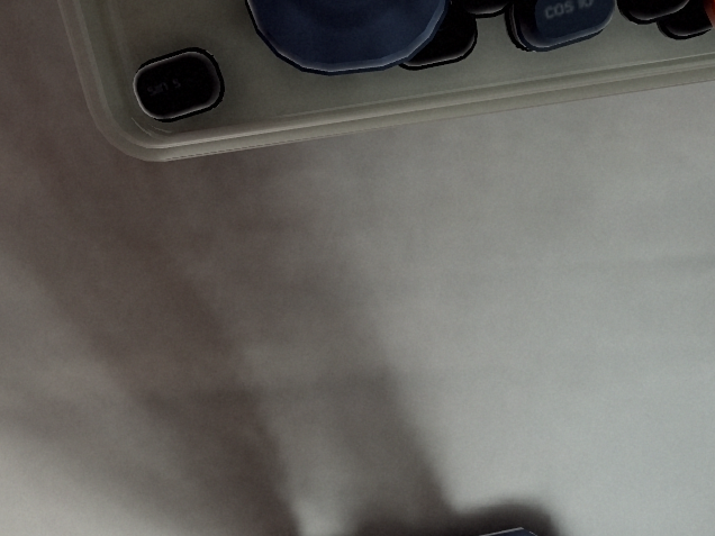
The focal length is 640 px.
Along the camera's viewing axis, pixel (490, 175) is 0.08 m out.
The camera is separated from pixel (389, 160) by 0.07 m.
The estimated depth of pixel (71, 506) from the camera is 0.09 m.
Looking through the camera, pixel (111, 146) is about 0.07 m away.
